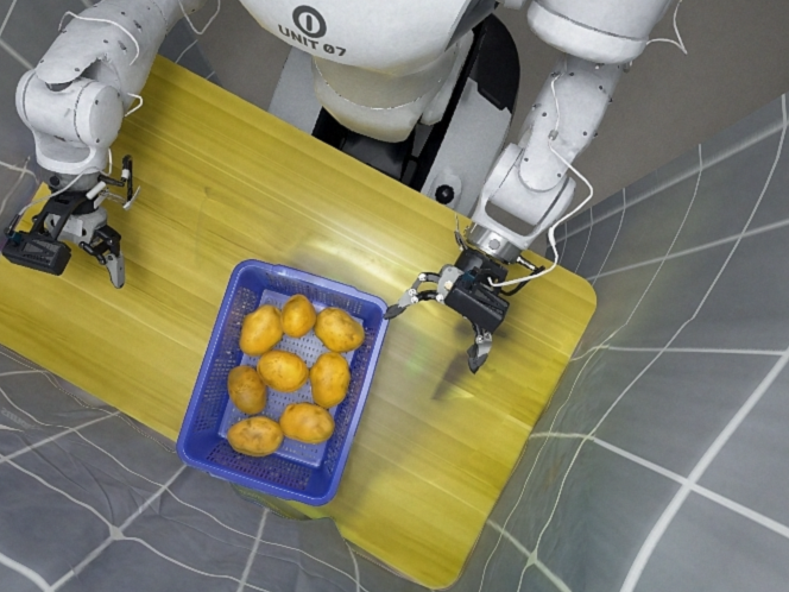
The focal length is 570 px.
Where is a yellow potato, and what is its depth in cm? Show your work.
Pixel: (286, 367)
Edges: (265, 353), (300, 388)
Size in the image = √((300 - 265)² + (388 - 353)²) = 49 px
Actual size ≈ 8.3 cm
Distance from the camera = focal length × actual size / size in the image = 570 × 8.3 / 49 = 96.6 cm
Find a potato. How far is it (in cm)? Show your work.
Pixel: (266, 335)
Edges: (261, 305), (261, 355)
Size in the image = 355 - 305 = 50 px
Actual size ≈ 8.4 cm
Distance from the camera = focal length × actual size / size in the image = 570 × 8.4 / 50 = 95.8 cm
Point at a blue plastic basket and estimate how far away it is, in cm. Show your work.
Pixel: (250, 275)
Edges: (249, 488), (318, 276)
Size in the image = √((318 - 249)² + (488 - 276)²) = 223 px
Actual size ≈ 34.7 cm
Distance from the camera = focal length × actual size / size in the image = 570 × 34.7 / 223 = 88.7 cm
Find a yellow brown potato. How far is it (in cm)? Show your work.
Pixel: (247, 383)
Edges: (247, 366), (247, 413)
Size in the image = 413 - 366 = 47 px
Actual size ≈ 7.9 cm
Distance from the camera = focal length × actual size / size in the image = 570 × 7.9 / 47 = 95.8 cm
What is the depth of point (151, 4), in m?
0.77
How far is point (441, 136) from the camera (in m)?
1.42
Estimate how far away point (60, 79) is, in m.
0.65
